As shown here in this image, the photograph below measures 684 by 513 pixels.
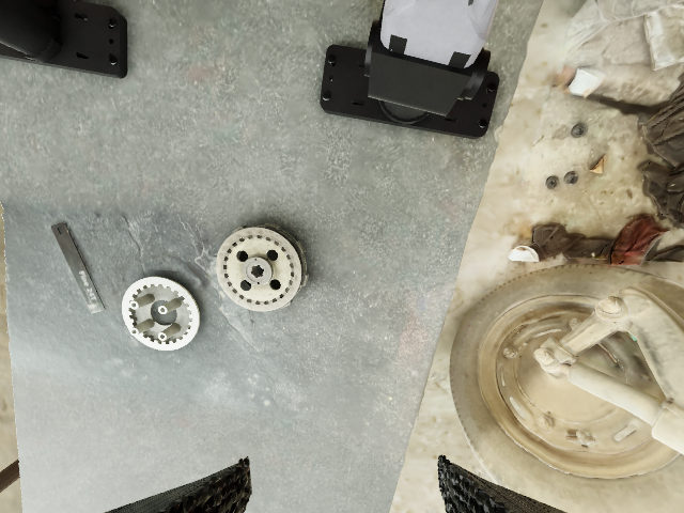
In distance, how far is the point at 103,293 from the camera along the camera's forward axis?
0.399 metres

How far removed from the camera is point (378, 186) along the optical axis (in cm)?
32.6

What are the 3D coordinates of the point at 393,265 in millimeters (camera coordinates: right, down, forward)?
(73, 12, 344)

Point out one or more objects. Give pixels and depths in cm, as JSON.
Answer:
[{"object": "white cup", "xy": [535, 255], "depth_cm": 54.2}, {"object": "maroon rag", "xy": [641, 234], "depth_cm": 52.9}, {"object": "clutch hub", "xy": [257, 258], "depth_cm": 33.0}, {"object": "silver pressure plate", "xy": [181, 335], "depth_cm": 39.4}]

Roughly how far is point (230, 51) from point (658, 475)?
0.717m

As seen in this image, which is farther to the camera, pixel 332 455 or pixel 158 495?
pixel 332 455

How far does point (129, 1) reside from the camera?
31.9 cm

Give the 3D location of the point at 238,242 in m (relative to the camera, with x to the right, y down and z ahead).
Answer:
(-0.125, -0.018, 0.333)

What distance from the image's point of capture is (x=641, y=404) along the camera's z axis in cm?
28.1

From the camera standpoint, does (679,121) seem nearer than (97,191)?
No

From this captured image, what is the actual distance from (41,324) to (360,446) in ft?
1.694

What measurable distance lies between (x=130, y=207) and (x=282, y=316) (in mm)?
249

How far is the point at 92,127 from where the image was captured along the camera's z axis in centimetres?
35.3

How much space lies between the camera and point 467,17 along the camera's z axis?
0.421ft

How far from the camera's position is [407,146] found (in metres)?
0.314

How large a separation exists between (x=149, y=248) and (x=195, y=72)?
23.5 cm

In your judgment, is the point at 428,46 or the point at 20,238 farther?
the point at 20,238

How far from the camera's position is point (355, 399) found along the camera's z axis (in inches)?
15.34
